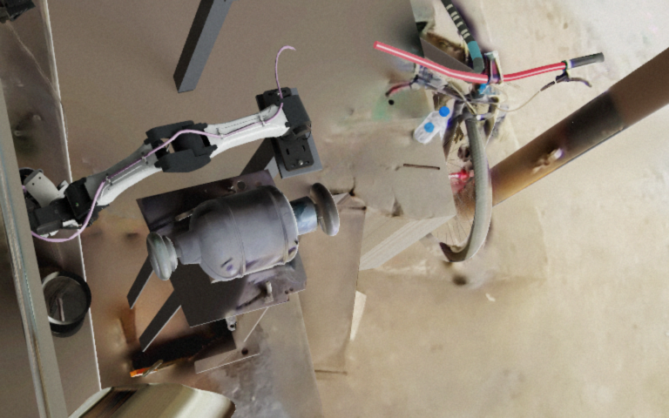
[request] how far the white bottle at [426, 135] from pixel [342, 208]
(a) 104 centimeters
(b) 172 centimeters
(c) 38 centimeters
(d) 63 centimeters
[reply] (c)
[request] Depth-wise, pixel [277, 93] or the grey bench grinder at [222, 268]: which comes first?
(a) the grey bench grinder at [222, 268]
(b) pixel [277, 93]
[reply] (a)
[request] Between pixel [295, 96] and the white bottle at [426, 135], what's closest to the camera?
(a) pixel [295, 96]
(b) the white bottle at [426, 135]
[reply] (a)
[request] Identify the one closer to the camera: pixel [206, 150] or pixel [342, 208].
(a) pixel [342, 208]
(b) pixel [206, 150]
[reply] (b)
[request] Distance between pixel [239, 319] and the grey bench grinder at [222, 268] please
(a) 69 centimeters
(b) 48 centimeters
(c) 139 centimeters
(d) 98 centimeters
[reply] (d)
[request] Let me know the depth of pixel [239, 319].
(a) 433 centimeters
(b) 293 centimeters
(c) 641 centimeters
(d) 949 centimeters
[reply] (b)
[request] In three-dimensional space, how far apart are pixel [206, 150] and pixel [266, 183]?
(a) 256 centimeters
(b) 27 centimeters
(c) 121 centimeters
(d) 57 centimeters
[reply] (b)
